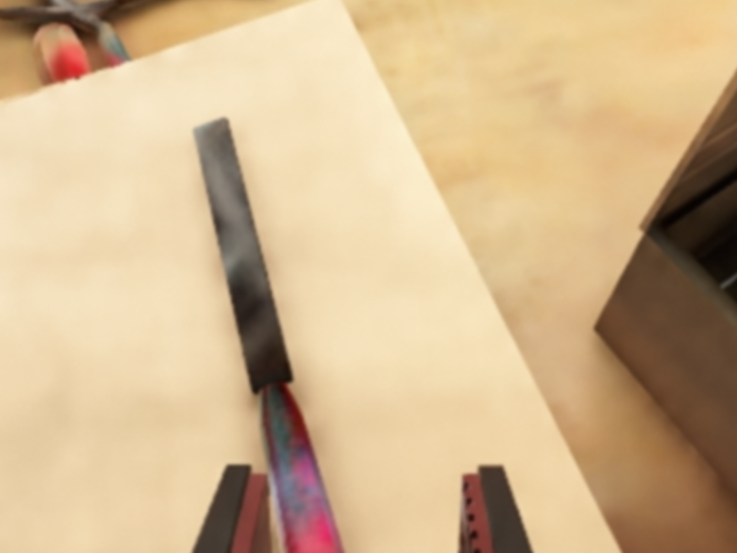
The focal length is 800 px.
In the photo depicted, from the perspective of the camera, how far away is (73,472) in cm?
23.5

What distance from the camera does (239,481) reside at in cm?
14.2

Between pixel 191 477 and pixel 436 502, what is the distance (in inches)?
2.76

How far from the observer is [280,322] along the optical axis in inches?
9.56

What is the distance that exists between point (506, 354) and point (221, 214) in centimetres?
10.2

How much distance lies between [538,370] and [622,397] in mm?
34

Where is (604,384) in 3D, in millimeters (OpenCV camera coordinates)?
(95, 43, 321)

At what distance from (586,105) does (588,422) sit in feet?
0.500

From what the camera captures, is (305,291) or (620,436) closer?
(305,291)

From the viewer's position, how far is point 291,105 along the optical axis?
283mm

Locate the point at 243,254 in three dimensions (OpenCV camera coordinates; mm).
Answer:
(-39, -7, 253)

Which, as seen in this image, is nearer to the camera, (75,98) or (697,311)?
(697,311)

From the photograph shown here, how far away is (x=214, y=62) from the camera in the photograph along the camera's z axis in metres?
0.293

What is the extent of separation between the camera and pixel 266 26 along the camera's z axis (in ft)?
0.980

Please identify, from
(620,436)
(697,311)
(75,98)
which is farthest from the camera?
(620,436)

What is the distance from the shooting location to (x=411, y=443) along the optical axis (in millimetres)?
231

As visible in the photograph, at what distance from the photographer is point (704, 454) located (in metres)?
0.303
